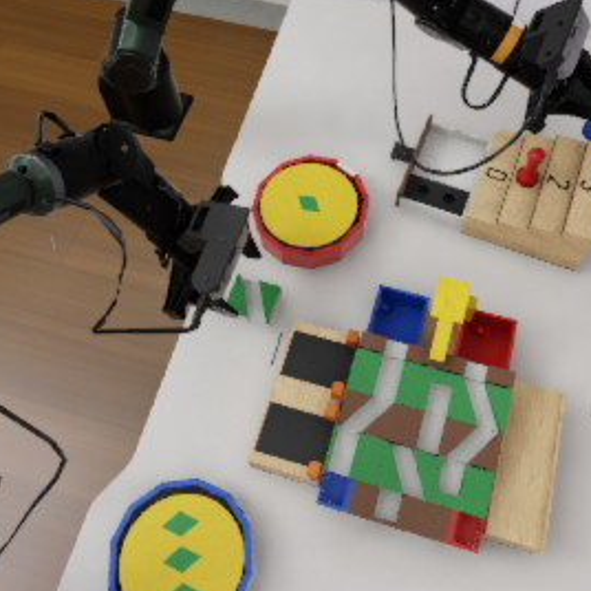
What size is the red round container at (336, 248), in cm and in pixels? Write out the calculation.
Actual span ≈ 15.2 cm
Edge pixels: (256, 227), (368, 195)
Apparent span = √((368 − 256)² + (227 − 195)²) = 116 px
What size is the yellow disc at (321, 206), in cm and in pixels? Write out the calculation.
Actual span ≈ 12.5 cm
Edge pixels: (260, 206), (357, 206)
Apparent span = 357 − 260 = 97 px
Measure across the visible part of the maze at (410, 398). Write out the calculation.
Actual span ≈ 32.0 cm
Edge pixels: (282, 359), (560, 445)
Apparent span = √((560 − 282)² + (445 − 359)²) = 291 px
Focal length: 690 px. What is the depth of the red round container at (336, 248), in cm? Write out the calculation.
Distance = focal length × actual span ÷ apparent span = 690 × 15.2 ÷ 116 = 90.4 cm
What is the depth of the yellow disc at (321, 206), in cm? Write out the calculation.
Distance = focal length × actual span ÷ apparent span = 690 × 12.5 ÷ 97 = 88.9 cm
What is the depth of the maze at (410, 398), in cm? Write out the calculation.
Distance = focal length × actual span ÷ apparent span = 690 × 32.0 ÷ 291 = 75.9 cm
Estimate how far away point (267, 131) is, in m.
1.004
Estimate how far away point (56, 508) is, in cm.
146.0
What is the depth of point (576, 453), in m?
0.788
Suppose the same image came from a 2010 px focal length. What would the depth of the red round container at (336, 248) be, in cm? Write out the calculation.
Distance = focal length × actual span ÷ apparent span = 2010 × 15.2 ÷ 116 = 263.4 cm
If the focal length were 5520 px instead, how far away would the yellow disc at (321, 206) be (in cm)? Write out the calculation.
Distance = focal length × actual span ÷ apparent span = 5520 × 12.5 ÷ 97 = 711.3 cm
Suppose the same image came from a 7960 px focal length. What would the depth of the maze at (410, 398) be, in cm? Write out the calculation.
Distance = focal length × actual span ÷ apparent span = 7960 × 32.0 ÷ 291 = 875.3 cm
